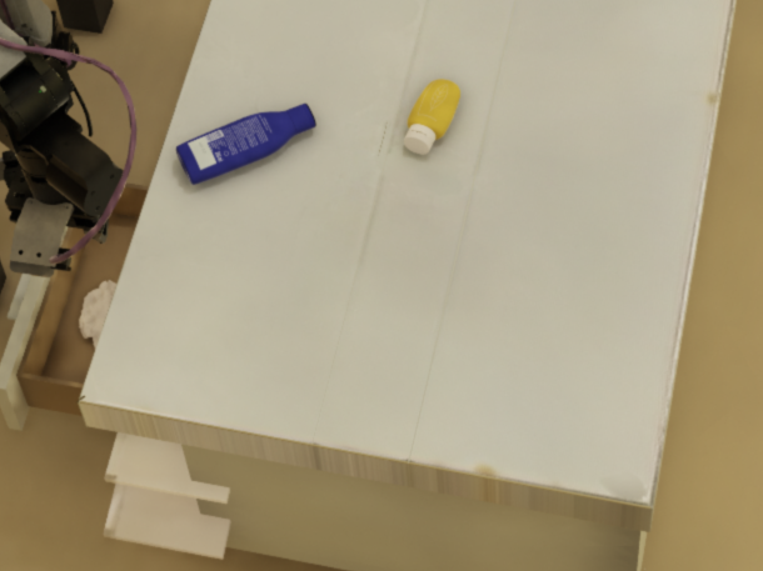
Prompt: How wide must the gripper open to fit around the yellow bottle at x=427, y=118?
Response: 0.05 m.

Prompt: Width of the blue bottle at x=223, y=154 please.
Response: 0.05 m.

Prompt: Longest visible extent of the blue bottle at x=223, y=154?
Response: 0.16 m.

Prompt: What is the direct line distance between the blue bottle at x=223, y=154 and the yellow bottle at x=427, y=118?
Response: 0.23 m.

